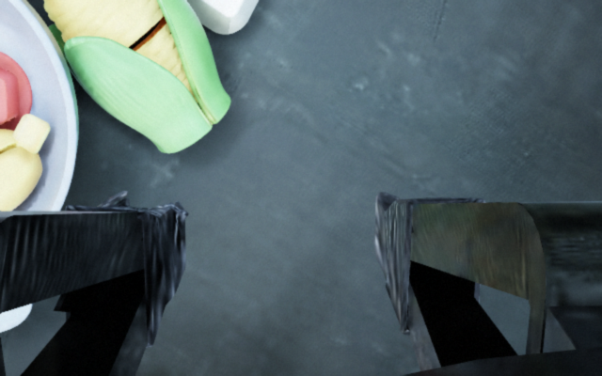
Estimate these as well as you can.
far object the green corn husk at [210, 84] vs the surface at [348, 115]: the surface at [348, 115]
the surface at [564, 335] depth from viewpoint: 63mm
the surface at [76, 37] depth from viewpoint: 230mm
